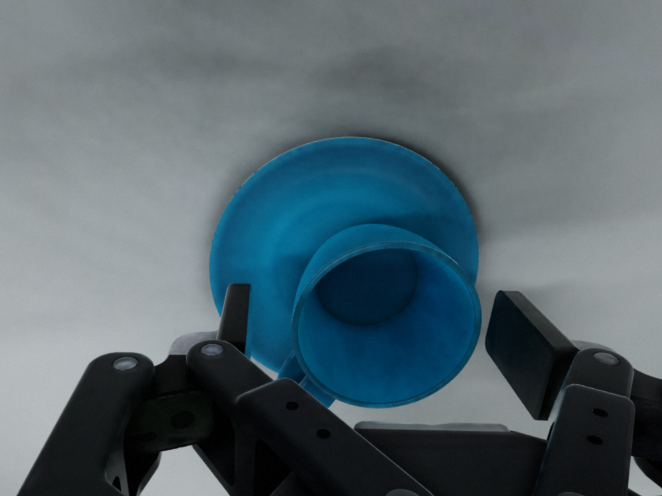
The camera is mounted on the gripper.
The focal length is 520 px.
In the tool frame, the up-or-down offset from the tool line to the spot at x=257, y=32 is 7.9 cm up.
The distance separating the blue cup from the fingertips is 3.0 cm.
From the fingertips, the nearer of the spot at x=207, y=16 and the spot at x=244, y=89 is the spot at x=244, y=89.
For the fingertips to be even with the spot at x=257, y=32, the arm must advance 3.3 cm.
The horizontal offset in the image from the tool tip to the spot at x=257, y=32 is 3.5 cm left.
